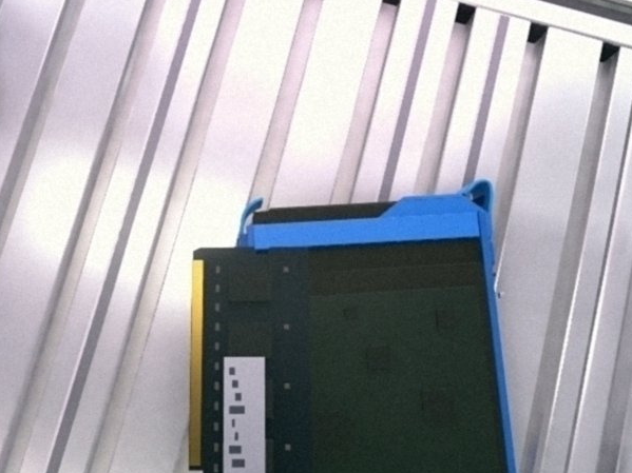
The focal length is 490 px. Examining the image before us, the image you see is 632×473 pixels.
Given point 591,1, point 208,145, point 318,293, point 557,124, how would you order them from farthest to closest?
point 591,1 > point 557,124 > point 208,145 > point 318,293

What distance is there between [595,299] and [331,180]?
145mm

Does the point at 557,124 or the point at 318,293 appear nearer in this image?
the point at 318,293

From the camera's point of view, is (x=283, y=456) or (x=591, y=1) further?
(x=591, y=1)

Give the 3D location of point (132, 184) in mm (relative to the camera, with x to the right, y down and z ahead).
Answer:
(-92, -25, 234)

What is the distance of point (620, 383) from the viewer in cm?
27.0

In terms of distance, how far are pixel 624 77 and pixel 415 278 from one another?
0.169 m

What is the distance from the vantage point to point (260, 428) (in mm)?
114

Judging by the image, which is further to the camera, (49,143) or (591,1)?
(591,1)

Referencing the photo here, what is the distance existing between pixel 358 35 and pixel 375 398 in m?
0.184

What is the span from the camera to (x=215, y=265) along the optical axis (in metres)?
0.122

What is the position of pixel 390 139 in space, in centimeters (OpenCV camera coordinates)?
(3.6, -4.9, 26.1)

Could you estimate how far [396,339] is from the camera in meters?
0.214

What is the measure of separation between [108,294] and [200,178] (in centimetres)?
7.3

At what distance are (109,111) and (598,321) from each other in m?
0.267

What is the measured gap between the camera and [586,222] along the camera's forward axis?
10.70 inches

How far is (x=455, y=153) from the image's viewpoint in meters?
0.265

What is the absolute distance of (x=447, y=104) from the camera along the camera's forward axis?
283 mm

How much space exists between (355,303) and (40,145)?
172mm

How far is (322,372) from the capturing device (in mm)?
206

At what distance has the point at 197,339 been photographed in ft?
0.386

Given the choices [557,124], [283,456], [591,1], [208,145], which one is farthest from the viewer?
[591,1]

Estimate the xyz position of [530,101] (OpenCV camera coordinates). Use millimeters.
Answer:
(110, -70, 281)
